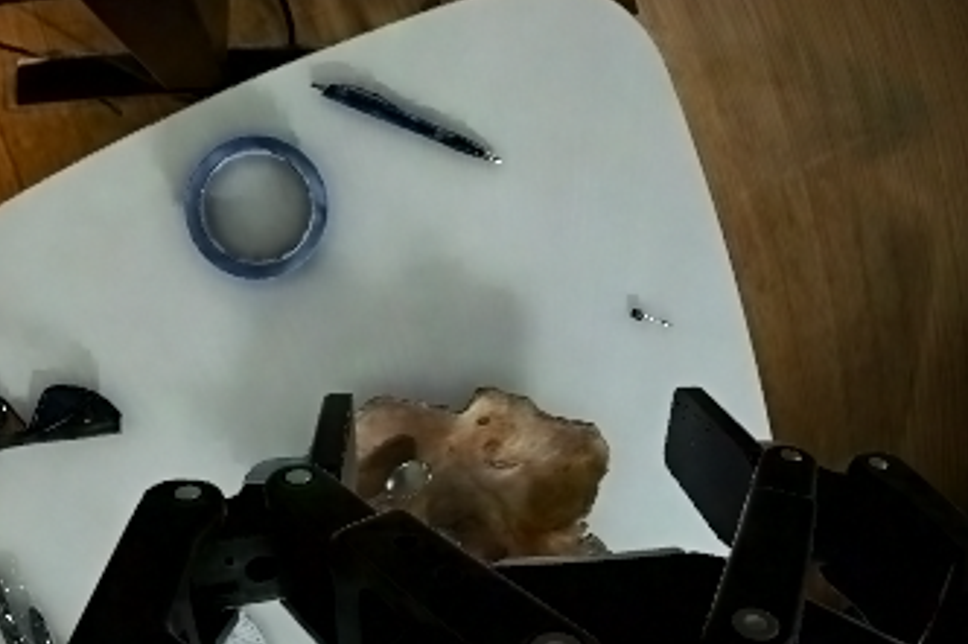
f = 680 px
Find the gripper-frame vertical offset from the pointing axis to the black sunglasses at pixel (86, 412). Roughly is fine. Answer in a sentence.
The TCP, moving up or down in the gripper's own frame to center on the black sunglasses at pixel (86, 412), needs to go 5 inches down.
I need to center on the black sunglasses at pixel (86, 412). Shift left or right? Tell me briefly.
Left, I think.
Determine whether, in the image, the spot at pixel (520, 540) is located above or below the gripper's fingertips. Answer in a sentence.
The spot at pixel (520, 540) appears below the gripper's fingertips in the image.
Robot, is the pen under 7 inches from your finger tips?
Nope.
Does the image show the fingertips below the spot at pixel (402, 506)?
Nope.
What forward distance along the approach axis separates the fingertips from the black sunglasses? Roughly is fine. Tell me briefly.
Looks like 10 inches.
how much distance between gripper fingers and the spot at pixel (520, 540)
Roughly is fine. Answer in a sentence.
The fingertips are 15 inches from the spot at pixel (520, 540).
